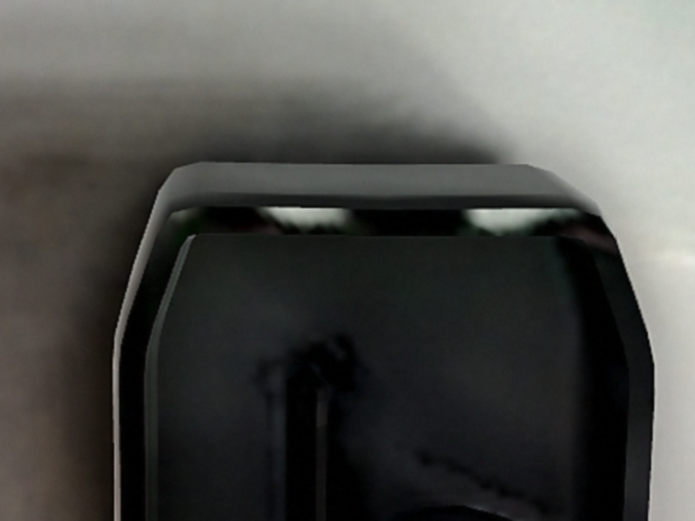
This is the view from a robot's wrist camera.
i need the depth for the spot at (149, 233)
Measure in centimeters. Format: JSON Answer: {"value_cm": 12.7}
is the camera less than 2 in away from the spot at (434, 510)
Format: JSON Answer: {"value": false}
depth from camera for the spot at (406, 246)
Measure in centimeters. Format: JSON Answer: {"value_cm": 13.0}
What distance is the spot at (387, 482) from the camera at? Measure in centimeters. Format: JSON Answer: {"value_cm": 13.5}
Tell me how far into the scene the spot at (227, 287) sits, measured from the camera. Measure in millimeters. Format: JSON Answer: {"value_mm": 131}
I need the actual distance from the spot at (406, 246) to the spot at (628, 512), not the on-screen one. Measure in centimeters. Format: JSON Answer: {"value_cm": 3.3}
